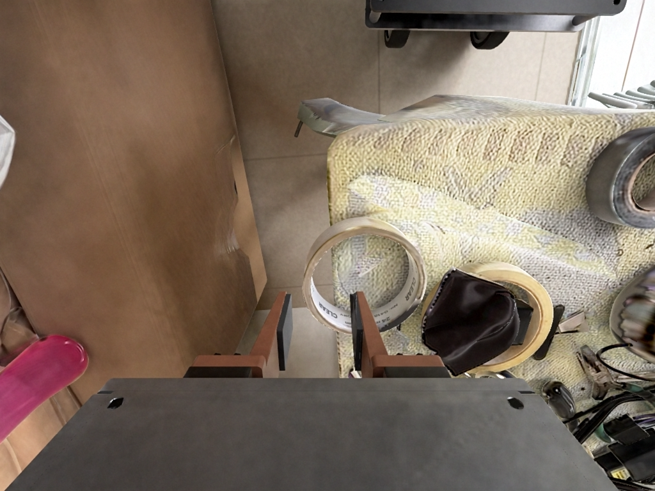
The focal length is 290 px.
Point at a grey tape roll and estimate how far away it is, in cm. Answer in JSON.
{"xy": [633, 153], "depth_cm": 18.9}
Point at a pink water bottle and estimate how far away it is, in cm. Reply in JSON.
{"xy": [38, 373], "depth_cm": 38.7}
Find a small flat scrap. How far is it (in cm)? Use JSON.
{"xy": [574, 325], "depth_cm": 26.0}
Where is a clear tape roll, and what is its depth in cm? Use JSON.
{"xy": [332, 317], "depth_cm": 23.4}
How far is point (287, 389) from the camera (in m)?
0.094
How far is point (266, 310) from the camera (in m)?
1.194
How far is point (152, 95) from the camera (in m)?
0.472
